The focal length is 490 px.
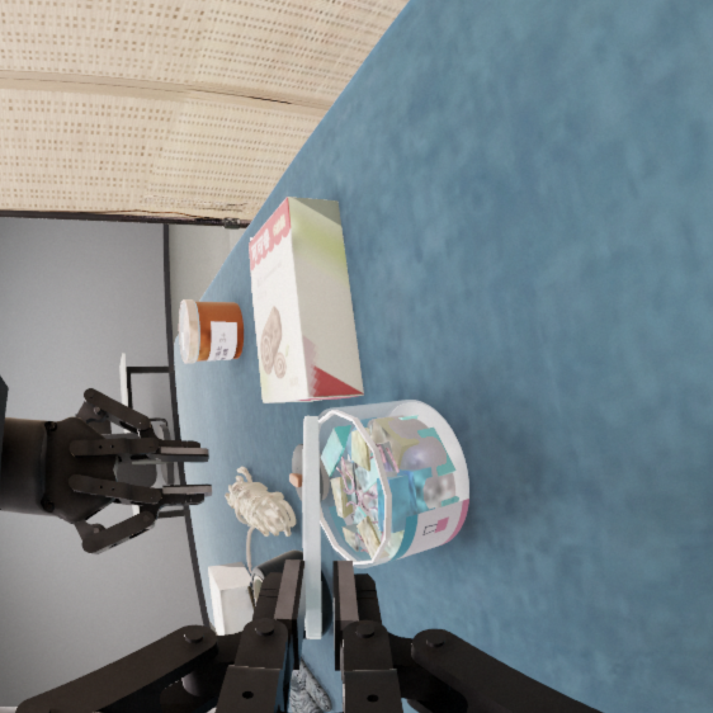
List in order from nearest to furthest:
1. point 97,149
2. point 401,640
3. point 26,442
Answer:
point 401,640, point 26,442, point 97,149

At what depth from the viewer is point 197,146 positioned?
1.15 metres

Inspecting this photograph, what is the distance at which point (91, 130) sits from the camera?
98.9 centimetres

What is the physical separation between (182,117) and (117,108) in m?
0.17

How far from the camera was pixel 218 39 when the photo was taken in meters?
0.81

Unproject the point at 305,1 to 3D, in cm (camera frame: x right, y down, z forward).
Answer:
(-9.0, -63.7, 72.2)

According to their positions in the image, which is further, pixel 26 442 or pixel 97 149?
pixel 97 149

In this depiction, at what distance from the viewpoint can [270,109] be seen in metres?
1.11

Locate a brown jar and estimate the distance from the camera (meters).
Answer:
(212, 346), 0.602 meters

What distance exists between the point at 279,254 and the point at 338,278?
5.1 centimetres

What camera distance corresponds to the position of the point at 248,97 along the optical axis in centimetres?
104.3

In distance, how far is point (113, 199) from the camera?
48.36 inches

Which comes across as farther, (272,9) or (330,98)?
(330,98)

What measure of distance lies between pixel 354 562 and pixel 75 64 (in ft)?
3.50

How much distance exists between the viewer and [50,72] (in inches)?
31.19

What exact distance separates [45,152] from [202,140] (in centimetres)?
42.7

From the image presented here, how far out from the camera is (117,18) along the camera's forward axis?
67.7 centimetres

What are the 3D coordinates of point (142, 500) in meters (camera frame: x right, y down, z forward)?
(-0.153, 0.112, 0.332)
